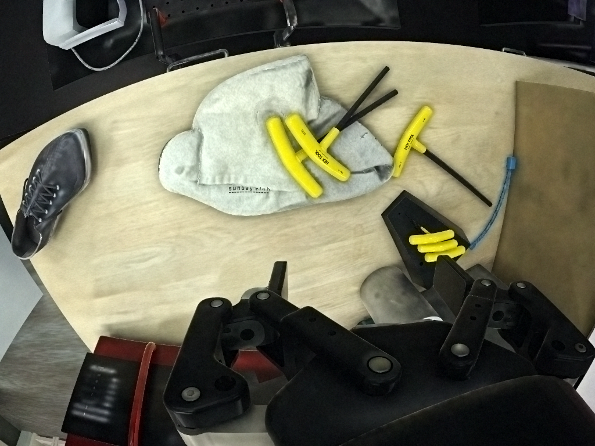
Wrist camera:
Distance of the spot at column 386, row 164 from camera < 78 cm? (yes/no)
Yes.
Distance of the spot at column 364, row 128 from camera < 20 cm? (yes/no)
No.
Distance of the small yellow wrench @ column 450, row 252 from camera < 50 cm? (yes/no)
Yes.
